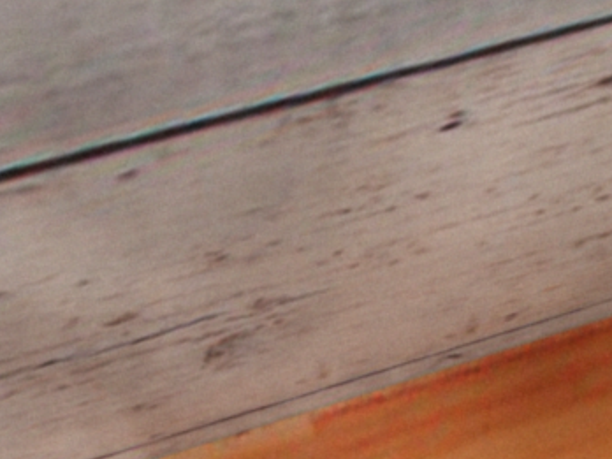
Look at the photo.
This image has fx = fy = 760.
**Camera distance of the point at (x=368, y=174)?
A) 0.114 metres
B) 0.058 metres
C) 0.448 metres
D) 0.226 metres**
A

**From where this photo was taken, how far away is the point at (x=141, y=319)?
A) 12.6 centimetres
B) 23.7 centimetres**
A

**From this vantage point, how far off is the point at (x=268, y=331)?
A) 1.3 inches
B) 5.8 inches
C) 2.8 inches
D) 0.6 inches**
B

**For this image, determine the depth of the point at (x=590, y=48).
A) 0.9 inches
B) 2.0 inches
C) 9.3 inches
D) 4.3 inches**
D

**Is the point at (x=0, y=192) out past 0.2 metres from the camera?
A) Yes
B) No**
B

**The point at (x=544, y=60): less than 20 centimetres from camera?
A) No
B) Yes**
B

